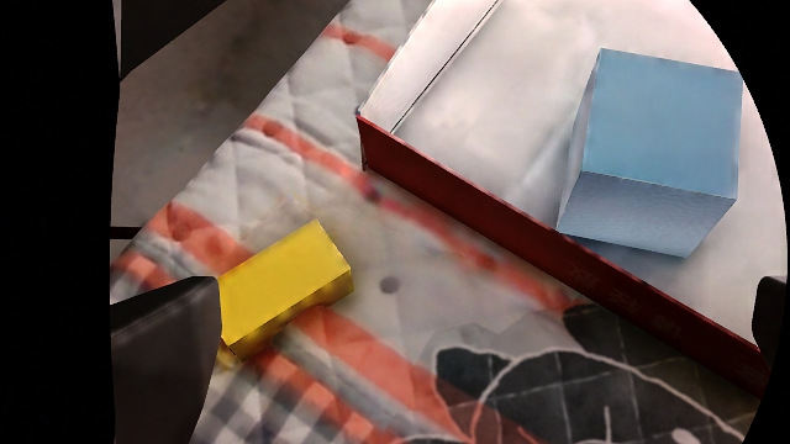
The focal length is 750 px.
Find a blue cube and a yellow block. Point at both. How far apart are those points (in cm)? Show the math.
Blue cube: pixel (649, 156), depth ≈ 29.1 cm
Yellow block: pixel (256, 305), depth ≈ 30.6 cm
Gap in the image plane ≈ 16.8 cm
Depth gap = 30.6 - 29.1 = 1.5 cm
Total distance = √(gap in the image plane² + depth gap²) = √(16.8² + 1.5²) = 16.9 cm
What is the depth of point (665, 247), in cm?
33.0
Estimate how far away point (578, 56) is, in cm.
38.4
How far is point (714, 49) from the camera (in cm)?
38.3
